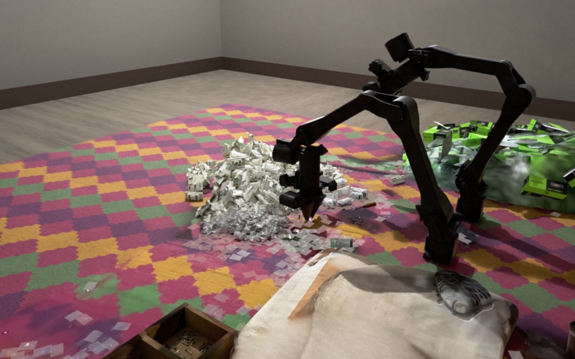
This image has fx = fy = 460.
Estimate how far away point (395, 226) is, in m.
1.26
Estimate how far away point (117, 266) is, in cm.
105.7
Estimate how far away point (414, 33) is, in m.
2.65
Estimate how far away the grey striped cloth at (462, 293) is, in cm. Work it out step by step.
Actual span ≈ 10.0 cm
Edges: (435, 280), (483, 304)
Apparent span = √((483 - 435)² + (304 - 280)²) = 54 px
Distance from the camera = focal length × actual span / apparent span = 460 × 10.0 / 54 = 85.2 cm
